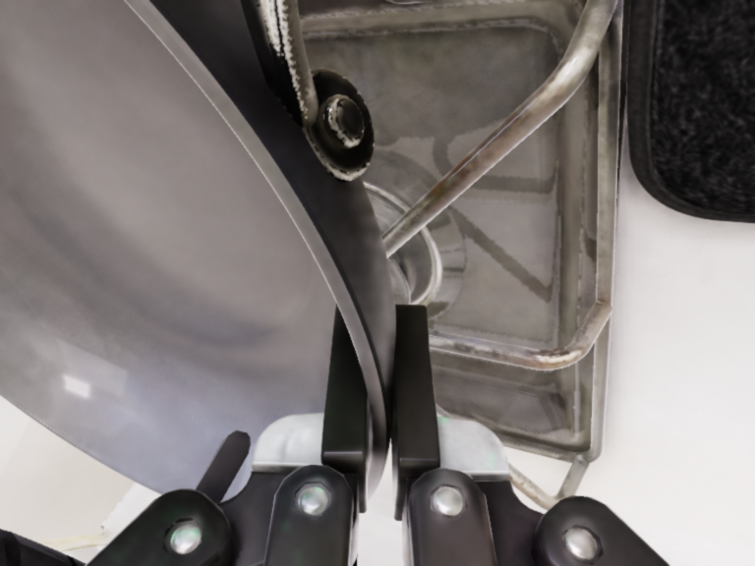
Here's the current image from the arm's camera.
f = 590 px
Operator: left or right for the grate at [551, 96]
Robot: right
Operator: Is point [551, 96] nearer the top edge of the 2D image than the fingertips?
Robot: yes
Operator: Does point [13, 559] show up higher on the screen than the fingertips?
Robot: no
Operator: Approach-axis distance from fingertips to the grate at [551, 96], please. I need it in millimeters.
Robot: approx. 45 millimeters
